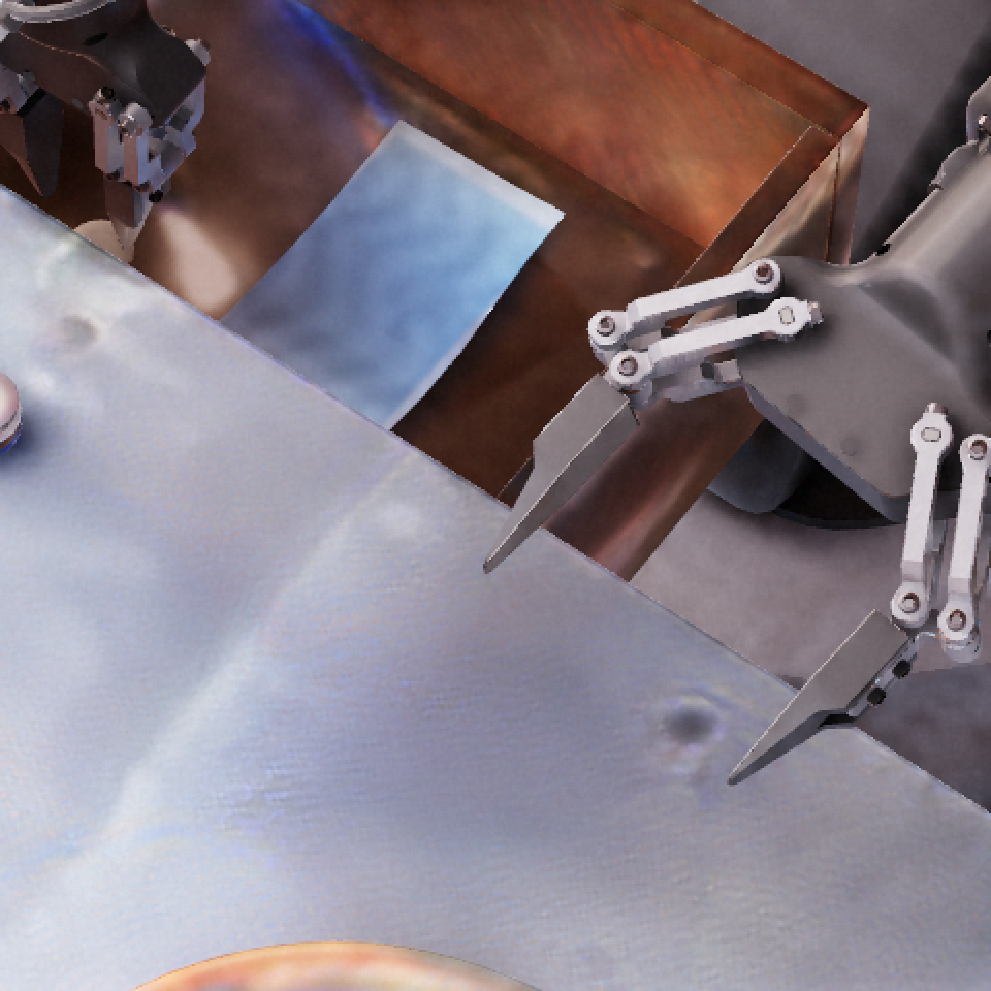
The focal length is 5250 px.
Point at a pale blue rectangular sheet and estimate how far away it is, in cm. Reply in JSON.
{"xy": [370, 345], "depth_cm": 181.4}
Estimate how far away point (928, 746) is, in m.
2.036
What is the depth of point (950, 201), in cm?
140.7
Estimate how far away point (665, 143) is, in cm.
180.5
